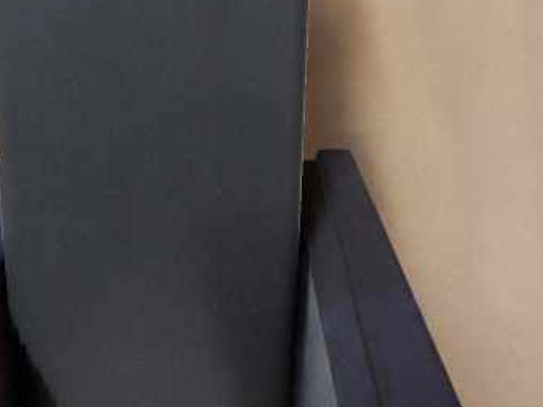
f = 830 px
As for the surface at column 529, row 10 and the surface at column 259, row 256, the farther away is the surface at column 529, row 10.
As for the surface at column 511, row 11 and the surface at column 353, row 320, the farther away is the surface at column 511, row 11.
As for the surface at column 404, row 94 and the surface at column 296, row 149, the farther away is the surface at column 404, row 94.
Seen from the camera, the surface at column 53, row 177 lies at a depth of 2.7 inches.
The distance separating the surface at column 259, row 256 and the surface at column 529, row 10 is roughly 2.8 inches.
